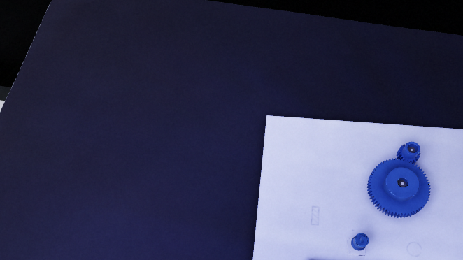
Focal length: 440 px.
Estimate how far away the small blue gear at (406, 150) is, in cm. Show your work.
Physical size ≈ 2.1 cm
Endpoints: (399, 148), (419, 155)
Size in pixels = √((419 - 399)² + (155 - 148)²) = 21 px
Distance = focal length × physical size / size in pixels = 440 × 2.1 / 21 = 44.0 cm
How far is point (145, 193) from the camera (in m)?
0.464
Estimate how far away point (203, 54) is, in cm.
52.6
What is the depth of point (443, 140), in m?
0.474
